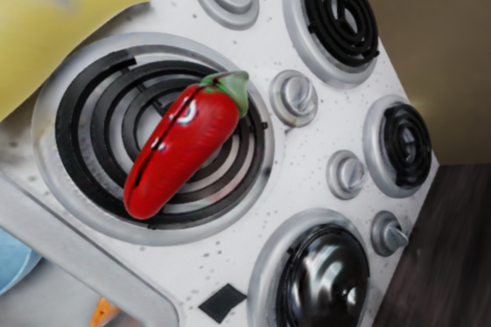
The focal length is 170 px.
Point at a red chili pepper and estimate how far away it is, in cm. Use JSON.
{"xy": [218, 107], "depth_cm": 7.5}
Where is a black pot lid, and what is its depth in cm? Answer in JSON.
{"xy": [318, 277], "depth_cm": 12.0}
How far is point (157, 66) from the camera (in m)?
0.094
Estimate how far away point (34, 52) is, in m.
0.071
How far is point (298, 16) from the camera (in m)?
0.151
